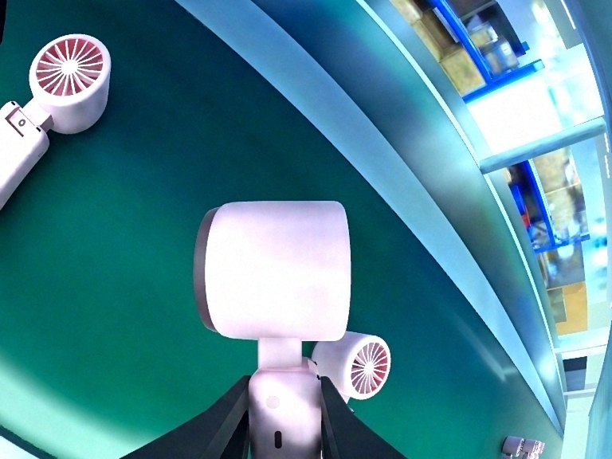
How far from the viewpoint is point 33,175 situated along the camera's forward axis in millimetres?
159

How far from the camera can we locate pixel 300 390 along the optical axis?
0.098 metres

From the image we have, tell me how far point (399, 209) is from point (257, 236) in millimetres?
386

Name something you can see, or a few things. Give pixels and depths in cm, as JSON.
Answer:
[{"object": "pink fan", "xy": [292, 283], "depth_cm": 10.1}]

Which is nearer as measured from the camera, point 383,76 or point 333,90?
point 333,90

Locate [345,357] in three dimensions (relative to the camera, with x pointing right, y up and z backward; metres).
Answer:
(0.033, -0.107, -0.239)

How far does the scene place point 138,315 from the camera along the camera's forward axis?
0.633ft

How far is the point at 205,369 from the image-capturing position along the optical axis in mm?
214

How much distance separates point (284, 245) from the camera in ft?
0.342

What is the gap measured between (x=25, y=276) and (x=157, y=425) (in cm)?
14.2

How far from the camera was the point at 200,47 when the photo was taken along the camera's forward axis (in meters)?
0.284

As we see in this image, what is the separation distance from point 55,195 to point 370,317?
0.346 meters

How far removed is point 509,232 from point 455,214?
2.111 feet

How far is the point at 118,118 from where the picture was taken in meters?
0.214

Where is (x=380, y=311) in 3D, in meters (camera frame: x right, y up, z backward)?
(0.095, -0.104, -0.372)

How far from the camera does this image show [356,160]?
0.411 metres

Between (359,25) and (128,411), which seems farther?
(359,25)

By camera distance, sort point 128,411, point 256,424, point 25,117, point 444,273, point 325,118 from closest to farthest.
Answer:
point 256,424
point 25,117
point 128,411
point 325,118
point 444,273
